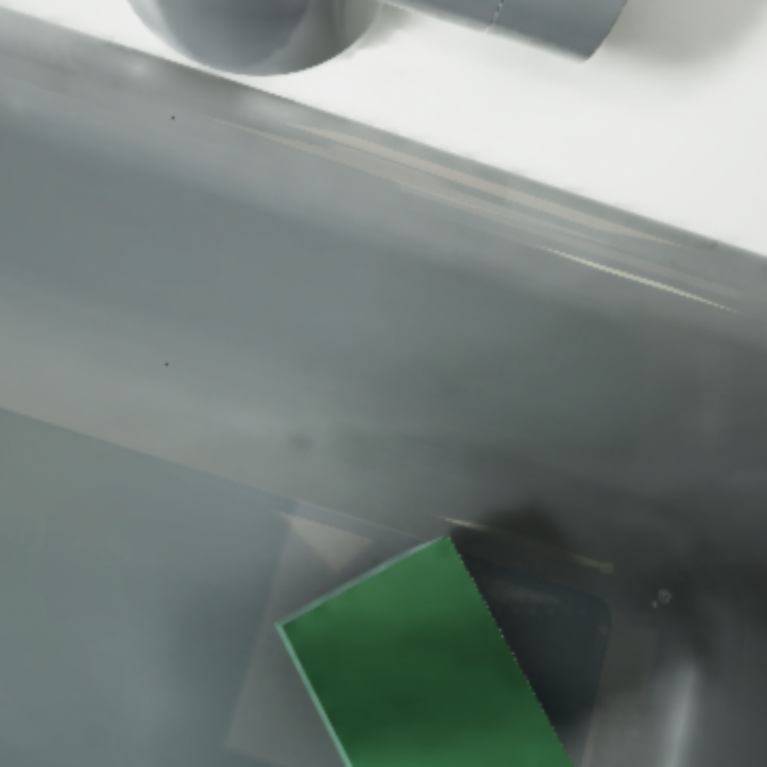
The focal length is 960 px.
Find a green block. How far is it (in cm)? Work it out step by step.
Pixel: (394, 638)
Edge pixels: (344, 764), (520, 668)
Size in pixels = sqrt((520 - 344)^2 + (764 - 668)^2) = 200 px
True size: about 2.6 cm
Depth = focal length * true size / size in pixels = 960 * 2.6 / 200 = 12.5 cm
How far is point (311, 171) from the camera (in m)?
0.111
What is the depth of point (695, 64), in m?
0.125
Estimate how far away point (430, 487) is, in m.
0.167
